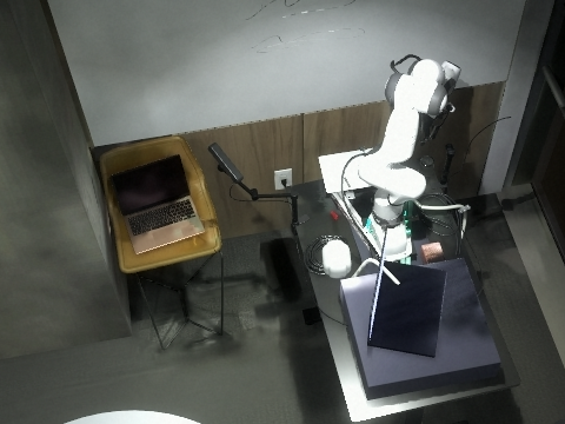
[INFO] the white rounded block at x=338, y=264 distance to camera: 3.40m
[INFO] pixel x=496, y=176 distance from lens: 4.66m
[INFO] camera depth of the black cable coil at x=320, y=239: 3.59m
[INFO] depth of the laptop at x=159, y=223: 3.83m
